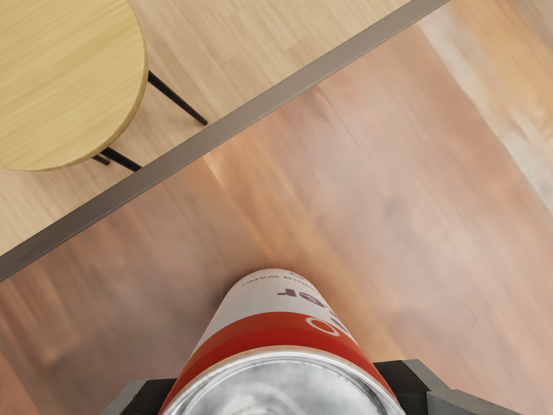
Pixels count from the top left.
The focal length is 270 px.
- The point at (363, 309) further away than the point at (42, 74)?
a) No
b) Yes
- a)
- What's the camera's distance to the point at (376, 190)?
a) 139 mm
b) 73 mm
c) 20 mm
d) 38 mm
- a)
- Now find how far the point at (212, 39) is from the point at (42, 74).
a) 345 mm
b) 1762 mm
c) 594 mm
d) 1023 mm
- c)
